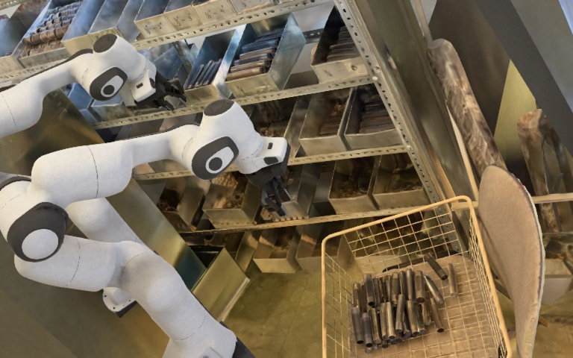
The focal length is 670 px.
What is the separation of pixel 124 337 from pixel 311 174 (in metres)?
0.916

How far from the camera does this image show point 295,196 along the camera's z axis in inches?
102.99

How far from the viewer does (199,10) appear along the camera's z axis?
6.269ft

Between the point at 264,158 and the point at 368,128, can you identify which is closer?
the point at 264,158

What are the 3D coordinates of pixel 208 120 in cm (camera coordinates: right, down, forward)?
(-16.9, -12.7, 146.2)

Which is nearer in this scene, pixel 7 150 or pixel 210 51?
pixel 7 150

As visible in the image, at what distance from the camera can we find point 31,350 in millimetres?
2407

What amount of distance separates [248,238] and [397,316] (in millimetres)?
1310

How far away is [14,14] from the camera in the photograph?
8.615ft

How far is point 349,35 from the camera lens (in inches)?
78.93

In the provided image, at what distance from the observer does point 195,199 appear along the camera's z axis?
9.442ft

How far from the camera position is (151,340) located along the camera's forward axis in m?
2.576

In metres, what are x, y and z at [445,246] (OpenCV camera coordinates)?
(0.590, 0.251, 2.512)

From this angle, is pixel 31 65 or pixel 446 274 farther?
pixel 31 65

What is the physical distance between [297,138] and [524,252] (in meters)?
0.997

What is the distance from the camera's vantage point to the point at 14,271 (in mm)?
2103

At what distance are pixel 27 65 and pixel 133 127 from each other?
1.670ft
